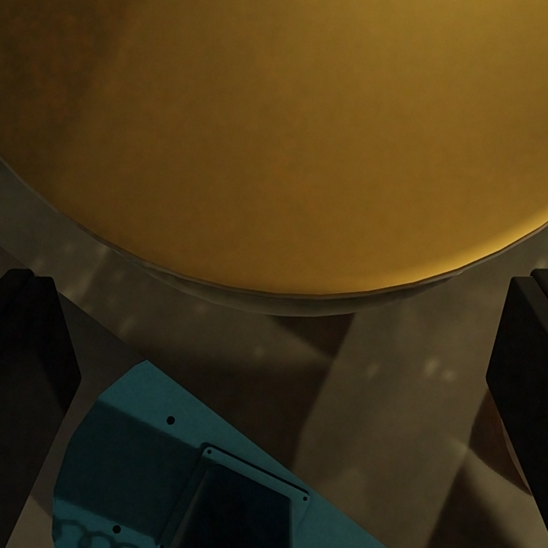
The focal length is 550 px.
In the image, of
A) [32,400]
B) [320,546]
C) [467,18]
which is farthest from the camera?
[320,546]

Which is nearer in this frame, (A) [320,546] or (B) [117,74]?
(B) [117,74]

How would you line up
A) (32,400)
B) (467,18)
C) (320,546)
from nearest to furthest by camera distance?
(467,18) → (32,400) → (320,546)

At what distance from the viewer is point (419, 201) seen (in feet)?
0.19

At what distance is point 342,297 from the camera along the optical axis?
0.197 ft

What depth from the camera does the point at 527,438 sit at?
7.8 cm

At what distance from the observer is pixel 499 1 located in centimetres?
5.6

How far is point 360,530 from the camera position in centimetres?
83.9

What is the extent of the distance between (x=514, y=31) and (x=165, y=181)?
40 mm

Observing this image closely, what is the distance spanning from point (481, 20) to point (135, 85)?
3.7 cm

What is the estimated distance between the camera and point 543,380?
7.3cm

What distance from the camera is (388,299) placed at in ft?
0.29

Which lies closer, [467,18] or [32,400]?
[467,18]

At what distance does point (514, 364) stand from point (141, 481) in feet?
2.81

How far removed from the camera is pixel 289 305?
8.5 cm

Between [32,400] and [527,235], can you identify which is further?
[32,400]

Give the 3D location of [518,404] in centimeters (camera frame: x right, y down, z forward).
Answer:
(3.7, 2.0, 8.1)

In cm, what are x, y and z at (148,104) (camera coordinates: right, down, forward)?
(-1.3, -1.8, 5.8)

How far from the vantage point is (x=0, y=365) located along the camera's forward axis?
71 millimetres

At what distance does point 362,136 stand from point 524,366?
0.04 meters

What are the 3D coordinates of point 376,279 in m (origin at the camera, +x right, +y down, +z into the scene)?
(0.011, 0.001, 0.058)

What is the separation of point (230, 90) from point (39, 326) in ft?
0.15
